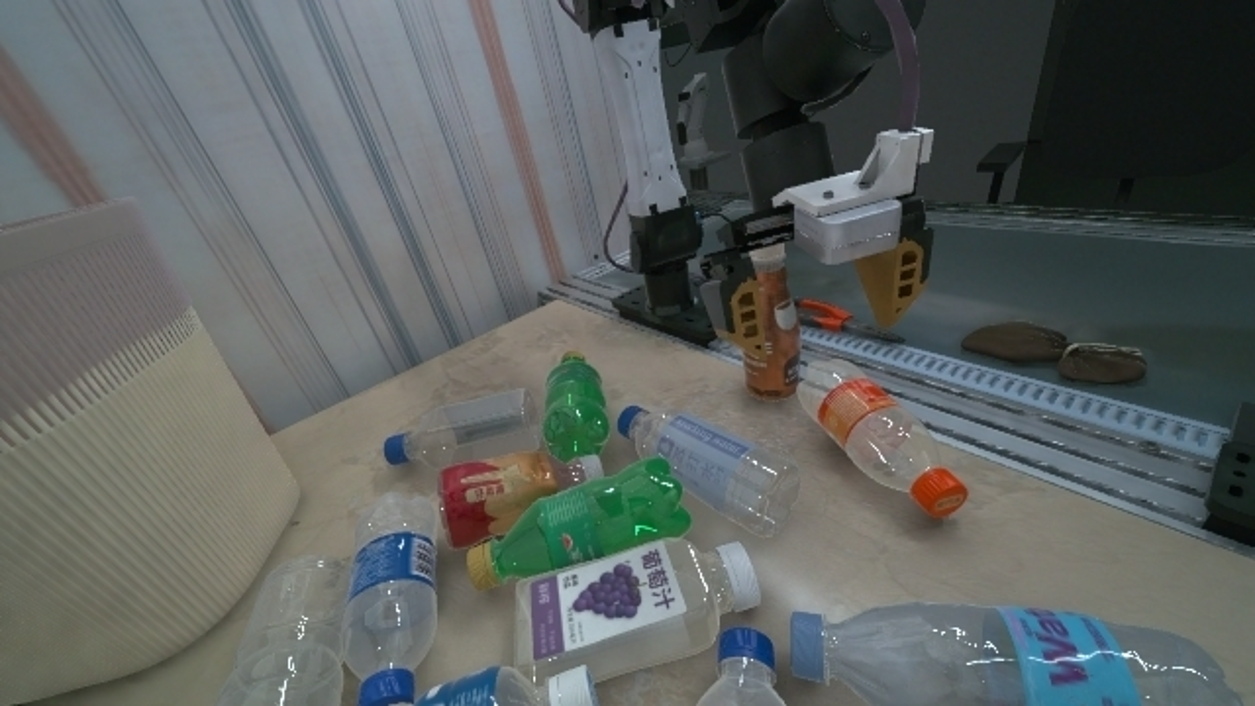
Operator: For a 1.5 inches opening, is the clear plastic bottle near 859,403 narrow enough?
Robot: no
Operator: Identify whichever of the plastic bottle near 555,626 and the beige bin near 155,459 lies farther from the camera.
Robot: the beige bin
Operator: What's the distance from my viewpoint to the green plastic bottle near 624,514? Roughly is fine.
Robot: 13 inches
